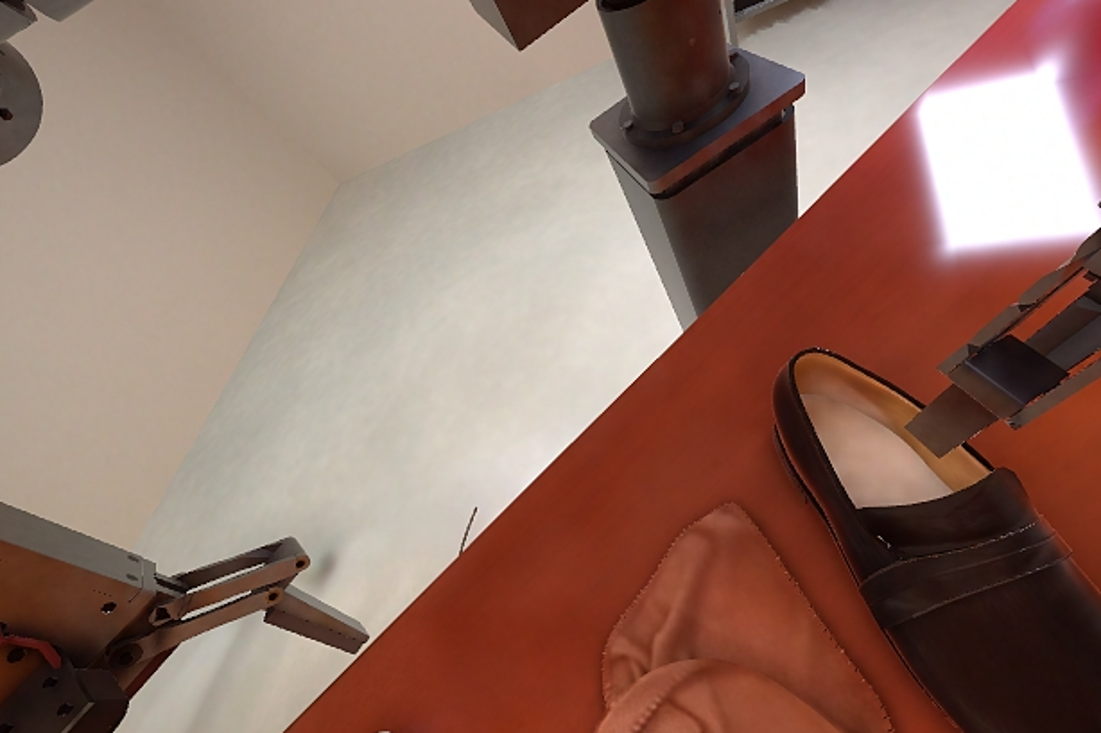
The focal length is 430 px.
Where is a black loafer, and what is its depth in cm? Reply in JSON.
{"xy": [944, 586], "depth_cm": 21.0}
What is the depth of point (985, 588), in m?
0.200
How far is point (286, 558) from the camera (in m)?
0.235
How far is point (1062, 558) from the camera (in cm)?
19.9
